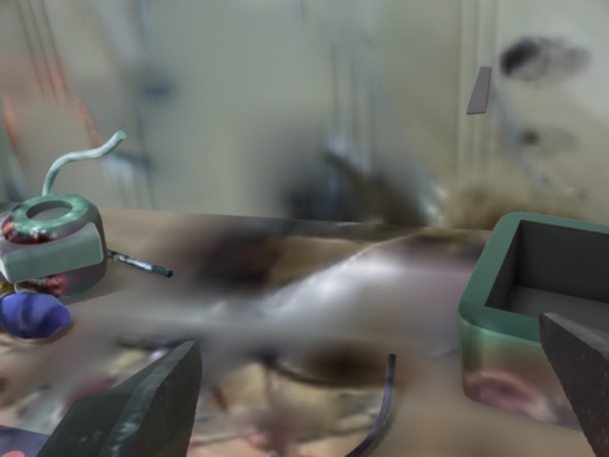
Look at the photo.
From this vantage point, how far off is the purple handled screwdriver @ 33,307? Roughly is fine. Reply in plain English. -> Seen from the camera, the purple handled screwdriver @ 33,307 lies at a depth of 43 centimeters.
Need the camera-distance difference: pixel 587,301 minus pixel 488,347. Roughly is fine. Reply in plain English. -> Behind pixel 488,347, at a greater camera distance, sits pixel 587,301, by 9 centimeters.
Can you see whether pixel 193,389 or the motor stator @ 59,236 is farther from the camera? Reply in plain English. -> Of pixel 193,389 and the motor stator @ 59,236, the more distant from the viewpoint is the motor stator @ 59,236.
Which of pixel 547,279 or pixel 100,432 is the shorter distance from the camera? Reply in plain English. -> Of pixel 547,279 and pixel 100,432, the camera is closer to pixel 100,432.
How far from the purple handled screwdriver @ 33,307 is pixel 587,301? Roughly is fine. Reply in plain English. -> The 3D distance between pixel 587,301 and the purple handled screwdriver @ 33,307 comes to 38 centimeters.
